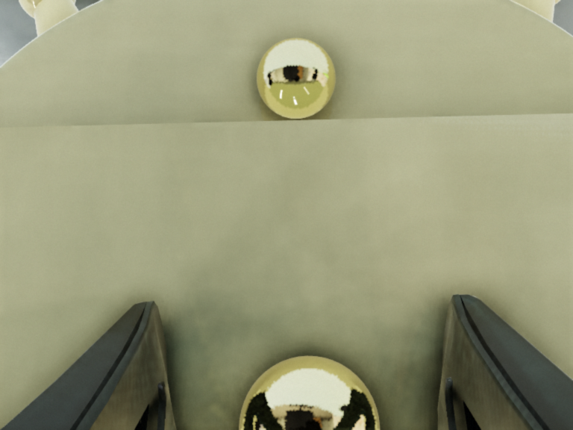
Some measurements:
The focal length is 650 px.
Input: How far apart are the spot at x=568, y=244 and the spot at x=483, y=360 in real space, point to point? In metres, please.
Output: 0.041 meters
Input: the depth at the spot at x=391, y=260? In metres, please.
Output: 0.109 meters
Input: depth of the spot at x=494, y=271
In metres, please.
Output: 0.108 meters
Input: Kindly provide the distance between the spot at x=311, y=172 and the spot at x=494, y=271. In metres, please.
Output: 0.035 meters
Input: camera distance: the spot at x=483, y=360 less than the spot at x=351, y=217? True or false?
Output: true
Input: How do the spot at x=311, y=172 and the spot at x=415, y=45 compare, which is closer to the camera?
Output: the spot at x=311, y=172
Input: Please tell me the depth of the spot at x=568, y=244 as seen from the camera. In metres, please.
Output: 0.109 meters
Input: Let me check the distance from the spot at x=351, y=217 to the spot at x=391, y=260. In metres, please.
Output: 0.010 meters
